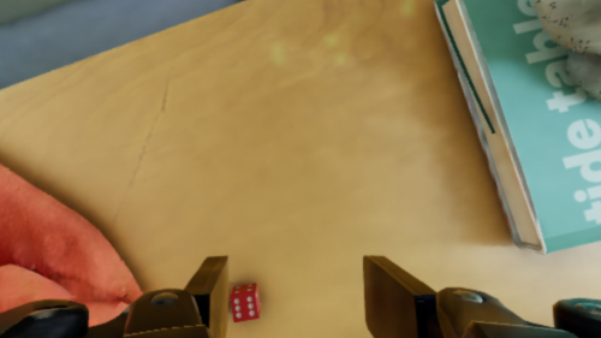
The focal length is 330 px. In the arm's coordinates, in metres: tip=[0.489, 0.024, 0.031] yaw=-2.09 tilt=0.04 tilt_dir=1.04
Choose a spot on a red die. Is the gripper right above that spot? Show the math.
Red die: at (243, 298)
Spot straight below the gripper: (286, 232)
Error right in the picture ≈ -0.024 m
Error up in the picture ≈ -0.032 m
Picture right, in the arm's axes = (cos(yaw), sin(yaw)) = (cos(-2.09), sin(-2.09)) = (-0.496, -0.868)
Picture up, in the arm's axes = (-sin(yaw), cos(yaw)) = (0.868, -0.496)
Move = error right × picture right + error up × picture up = -0.024 × (-0.496, -0.868) + (-0.032) × (0.868, -0.496) = (-0.016, 0.037) m
Goal = tip + move = (0.489, 0.024) + (-0.016, 0.037) = (0.473, 0.061) m
Distance to move = √((-0.016)² + 0.037²) = 0.040 m
Lined up (within 0.02 m)? 0.040 ≥ 0.02, so no
